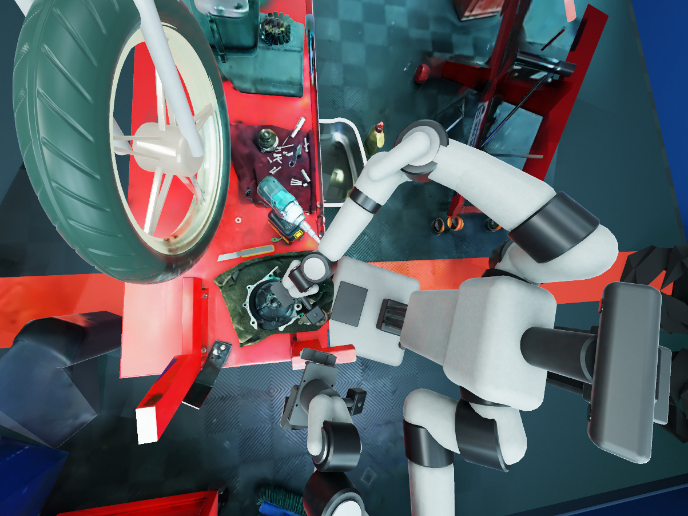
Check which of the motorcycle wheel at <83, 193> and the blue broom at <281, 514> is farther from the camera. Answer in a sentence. The blue broom, it's more distant.
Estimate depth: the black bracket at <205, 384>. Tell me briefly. 31.1 inches or so.
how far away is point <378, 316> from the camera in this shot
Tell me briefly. 54.6 inches from the camera.
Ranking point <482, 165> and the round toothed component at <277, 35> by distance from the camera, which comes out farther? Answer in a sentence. It would be the round toothed component at <277, 35>.
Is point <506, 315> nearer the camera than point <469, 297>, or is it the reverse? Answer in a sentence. Pretty sure it's point <506, 315>.
